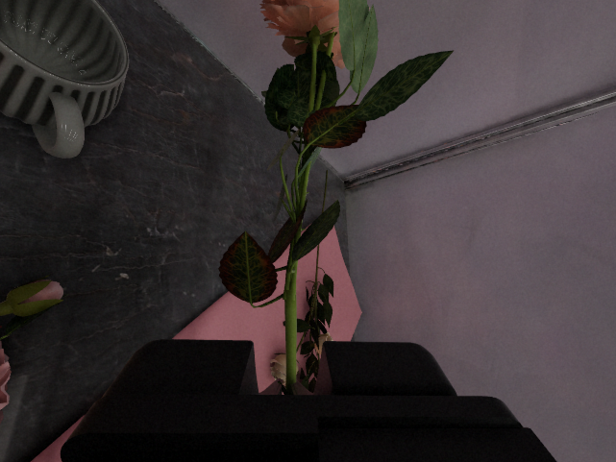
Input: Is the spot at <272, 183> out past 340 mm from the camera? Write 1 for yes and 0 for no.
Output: 1
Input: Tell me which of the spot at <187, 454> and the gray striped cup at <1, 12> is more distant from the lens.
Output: The gray striped cup at <1, 12>
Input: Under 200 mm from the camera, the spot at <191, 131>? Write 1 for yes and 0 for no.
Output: 0
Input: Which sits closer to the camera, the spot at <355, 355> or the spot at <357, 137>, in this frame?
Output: The spot at <355, 355>
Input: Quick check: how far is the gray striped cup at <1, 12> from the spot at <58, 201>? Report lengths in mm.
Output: 149 mm
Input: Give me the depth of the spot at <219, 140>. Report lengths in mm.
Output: 384 mm
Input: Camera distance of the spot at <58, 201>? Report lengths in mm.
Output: 217 mm
